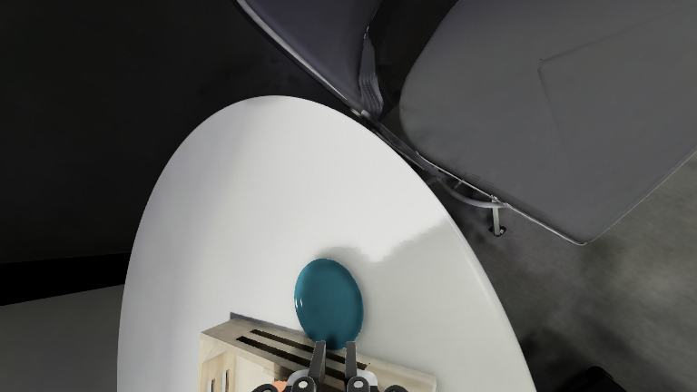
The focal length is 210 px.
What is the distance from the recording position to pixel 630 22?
34.4 cm

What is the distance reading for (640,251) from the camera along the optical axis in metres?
0.808

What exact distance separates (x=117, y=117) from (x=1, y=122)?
211 mm

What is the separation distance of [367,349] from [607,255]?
1222mm

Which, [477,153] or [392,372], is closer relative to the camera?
[392,372]

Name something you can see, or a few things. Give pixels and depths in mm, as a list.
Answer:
- blue plate (319, 313): 250 mm

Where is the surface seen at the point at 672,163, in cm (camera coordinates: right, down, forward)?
(48.7, -4.8, 31.0)

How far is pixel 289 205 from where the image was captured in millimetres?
300

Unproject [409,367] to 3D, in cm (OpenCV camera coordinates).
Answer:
(5.9, 16.4, 19.7)

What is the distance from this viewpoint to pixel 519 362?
0.524ft

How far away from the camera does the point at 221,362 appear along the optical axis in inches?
11.80

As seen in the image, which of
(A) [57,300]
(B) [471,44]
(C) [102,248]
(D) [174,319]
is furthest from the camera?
(C) [102,248]

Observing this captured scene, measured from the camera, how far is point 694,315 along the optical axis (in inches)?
28.80

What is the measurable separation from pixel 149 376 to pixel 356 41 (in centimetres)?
78.3

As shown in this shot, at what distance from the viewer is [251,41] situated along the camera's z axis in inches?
27.42

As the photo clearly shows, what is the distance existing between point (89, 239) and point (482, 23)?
1.587 metres

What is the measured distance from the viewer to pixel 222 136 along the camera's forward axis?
1.362ft

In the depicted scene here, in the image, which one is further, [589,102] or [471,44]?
[471,44]
